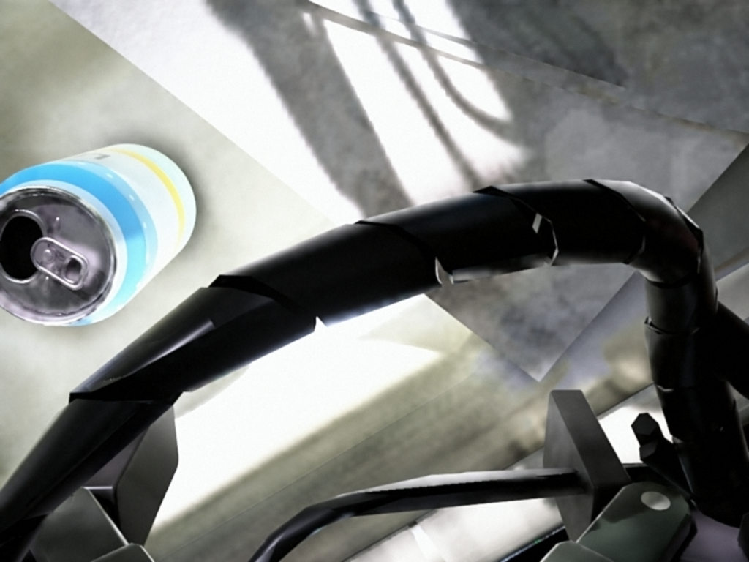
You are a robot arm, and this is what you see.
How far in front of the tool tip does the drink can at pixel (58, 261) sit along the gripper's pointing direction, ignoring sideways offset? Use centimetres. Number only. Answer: 10.4
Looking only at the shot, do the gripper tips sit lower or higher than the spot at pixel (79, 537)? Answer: higher
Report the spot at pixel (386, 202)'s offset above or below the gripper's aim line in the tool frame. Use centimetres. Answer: up: 3.9
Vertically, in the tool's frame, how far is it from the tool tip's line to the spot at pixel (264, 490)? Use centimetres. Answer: down: 5.7
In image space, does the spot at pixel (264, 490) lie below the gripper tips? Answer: yes
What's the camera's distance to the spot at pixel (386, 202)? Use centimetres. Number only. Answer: 20.2
